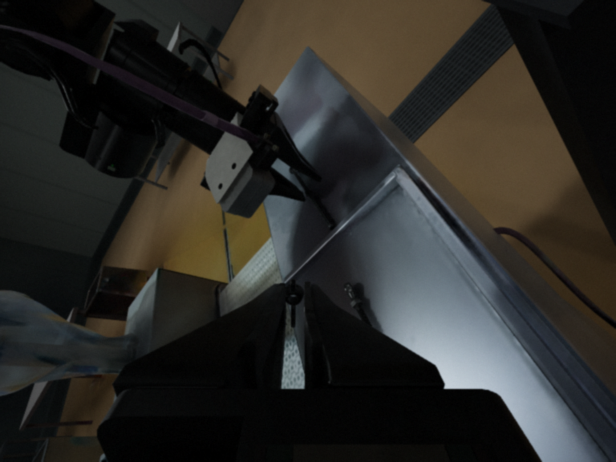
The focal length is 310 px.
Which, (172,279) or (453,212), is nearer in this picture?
(453,212)

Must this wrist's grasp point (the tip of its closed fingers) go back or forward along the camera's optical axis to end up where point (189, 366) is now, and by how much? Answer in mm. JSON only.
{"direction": "back", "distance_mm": 77}

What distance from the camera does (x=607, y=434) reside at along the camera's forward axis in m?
0.125

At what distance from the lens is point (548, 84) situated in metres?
0.347

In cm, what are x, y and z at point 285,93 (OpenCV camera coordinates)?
(-3.6, -21.8, 48.6)

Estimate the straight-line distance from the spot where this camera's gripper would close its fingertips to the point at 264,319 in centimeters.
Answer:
5.3

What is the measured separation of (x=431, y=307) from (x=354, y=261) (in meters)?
0.079

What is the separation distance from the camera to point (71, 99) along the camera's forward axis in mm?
222

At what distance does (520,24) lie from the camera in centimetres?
29.0

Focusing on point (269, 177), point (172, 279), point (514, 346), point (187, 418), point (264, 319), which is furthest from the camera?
point (172, 279)

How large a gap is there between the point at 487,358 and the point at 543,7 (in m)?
0.223

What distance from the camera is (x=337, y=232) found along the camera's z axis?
0.921ft

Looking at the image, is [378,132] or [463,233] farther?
[378,132]

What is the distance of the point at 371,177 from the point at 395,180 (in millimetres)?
34

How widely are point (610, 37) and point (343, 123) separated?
26.1cm

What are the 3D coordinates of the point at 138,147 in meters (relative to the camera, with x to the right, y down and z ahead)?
(-0.158, -0.078, 0.285)

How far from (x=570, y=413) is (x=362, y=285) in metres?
0.140

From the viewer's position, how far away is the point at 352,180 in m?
0.301

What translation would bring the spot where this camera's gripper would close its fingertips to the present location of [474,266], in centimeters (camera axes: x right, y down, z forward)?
(10.6, -0.7, 4.8)

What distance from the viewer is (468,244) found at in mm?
197

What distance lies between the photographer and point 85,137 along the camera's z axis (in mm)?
276

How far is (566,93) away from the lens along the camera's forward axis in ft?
1.078

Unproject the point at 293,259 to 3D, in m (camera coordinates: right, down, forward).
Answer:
(-0.016, 0.031, 0.333)

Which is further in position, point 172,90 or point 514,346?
point 172,90

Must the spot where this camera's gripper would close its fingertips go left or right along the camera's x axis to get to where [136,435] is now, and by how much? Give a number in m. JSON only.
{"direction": "left", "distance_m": 0.023}

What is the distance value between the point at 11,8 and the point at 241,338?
25.5 centimetres

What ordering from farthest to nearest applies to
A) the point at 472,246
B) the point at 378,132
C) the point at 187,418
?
the point at 378,132 → the point at 472,246 → the point at 187,418
